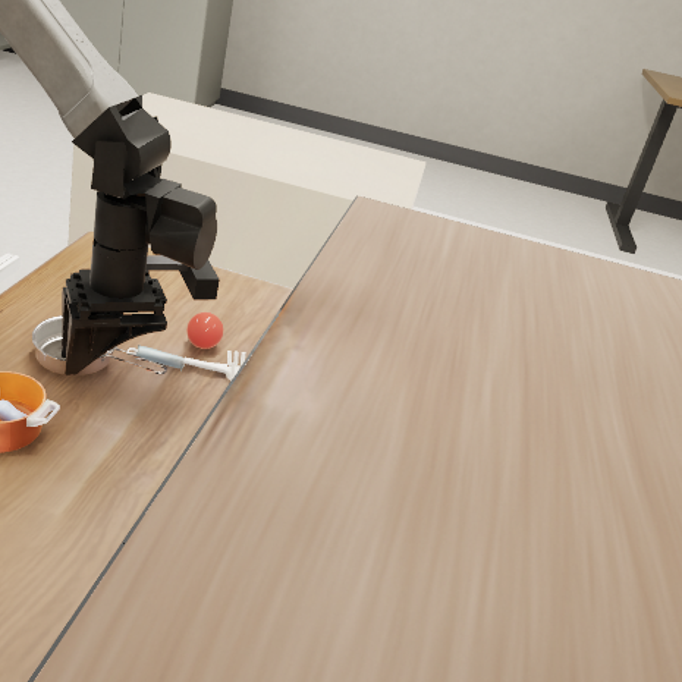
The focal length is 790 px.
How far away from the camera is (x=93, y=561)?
0.671 meters

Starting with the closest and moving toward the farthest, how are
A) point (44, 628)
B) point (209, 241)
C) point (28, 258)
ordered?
1. point (44, 628)
2. point (209, 241)
3. point (28, 258)

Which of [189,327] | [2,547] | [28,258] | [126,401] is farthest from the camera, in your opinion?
[28,258]

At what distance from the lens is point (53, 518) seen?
70.0 centimetres

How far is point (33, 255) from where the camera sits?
2.573 metres

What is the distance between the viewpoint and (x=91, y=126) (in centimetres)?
72.0

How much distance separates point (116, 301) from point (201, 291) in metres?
0.088

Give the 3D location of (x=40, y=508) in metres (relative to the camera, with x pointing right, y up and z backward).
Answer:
(-0.274, -0.150, -0.706)

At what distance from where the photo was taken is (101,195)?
770 millimetres

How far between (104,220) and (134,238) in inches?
1.32

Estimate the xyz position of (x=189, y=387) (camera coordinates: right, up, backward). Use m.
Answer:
(-0.179, -0.054, -0.912)

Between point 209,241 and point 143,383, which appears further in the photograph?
point 143,383

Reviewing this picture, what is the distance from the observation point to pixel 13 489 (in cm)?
71.8

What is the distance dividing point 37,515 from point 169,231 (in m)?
0.288

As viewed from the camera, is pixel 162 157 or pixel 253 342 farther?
pixel 253 342

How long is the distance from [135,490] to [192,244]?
0.793 feet

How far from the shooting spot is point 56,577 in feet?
2.127

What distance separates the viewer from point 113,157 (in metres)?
0.723

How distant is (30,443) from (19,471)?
1.63 inches

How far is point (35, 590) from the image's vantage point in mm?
633

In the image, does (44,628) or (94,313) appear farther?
(94,313)

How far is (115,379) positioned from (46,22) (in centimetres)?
38.9

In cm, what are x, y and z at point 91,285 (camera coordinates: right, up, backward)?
(-26.5, 5.8, -81.3)
